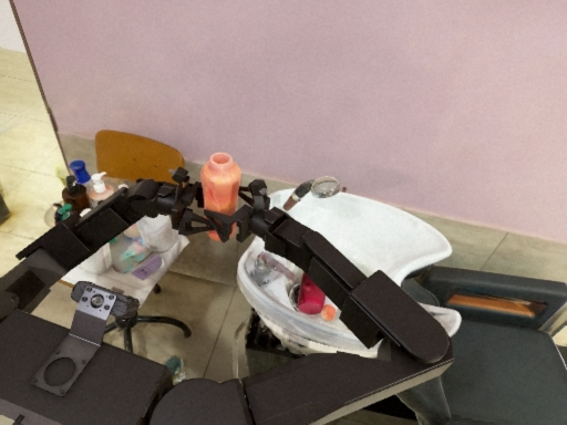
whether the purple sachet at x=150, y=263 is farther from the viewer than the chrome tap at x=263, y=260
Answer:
yes
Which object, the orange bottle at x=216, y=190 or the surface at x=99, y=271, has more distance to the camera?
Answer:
the surface at x=99, y=271
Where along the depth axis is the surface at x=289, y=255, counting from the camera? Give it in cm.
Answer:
77.3 cm
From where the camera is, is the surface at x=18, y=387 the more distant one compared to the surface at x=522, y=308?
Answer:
no
